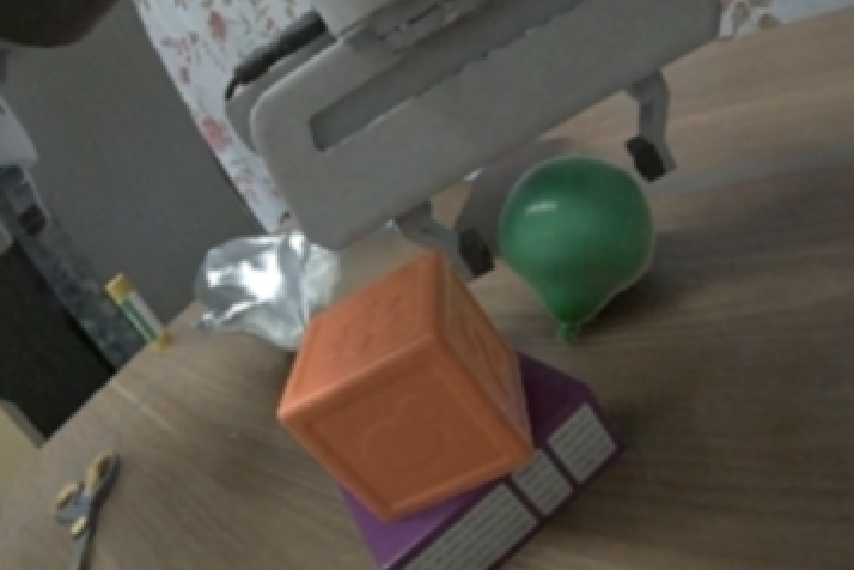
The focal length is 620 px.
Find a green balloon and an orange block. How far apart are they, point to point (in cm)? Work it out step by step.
Green balloon: pixel (580, 247), depth ≈ 24.3 cm
Orange block: pixel (395, 358), depth ≈ 15.4 cm
Difference across the image ≈ 6.7 cm
Depth difference = 24.3 - 15.4 = 8.9 cm
Straight-line distance = √(difference across the image² + depth difference²) = √(6.7² + 8.9²) = 11.1 cm
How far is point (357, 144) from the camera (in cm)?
24.0
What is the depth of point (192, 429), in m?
0.412
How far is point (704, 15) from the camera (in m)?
0.225
